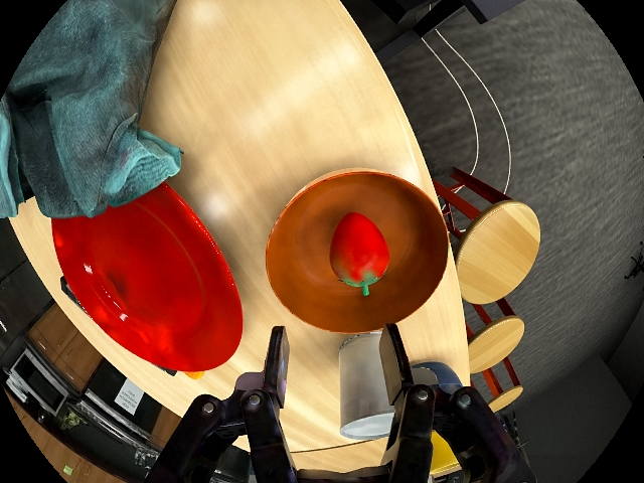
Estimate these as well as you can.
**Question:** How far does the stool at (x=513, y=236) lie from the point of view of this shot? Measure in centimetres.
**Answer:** The stool at (x=513, y=236) sits about 53.1 cm away.

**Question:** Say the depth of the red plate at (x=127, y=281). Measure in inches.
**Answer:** 8.1 in from the camera.

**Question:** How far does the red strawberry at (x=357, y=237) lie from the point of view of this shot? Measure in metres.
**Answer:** 0.144 m from the camera.

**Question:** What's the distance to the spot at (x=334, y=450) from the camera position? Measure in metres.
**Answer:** The spot at (x=334, y=450) sits about 0.443 m away.

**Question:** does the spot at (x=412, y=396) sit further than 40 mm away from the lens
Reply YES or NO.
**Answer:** YES

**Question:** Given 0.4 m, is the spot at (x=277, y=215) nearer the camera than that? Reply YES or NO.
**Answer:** YES

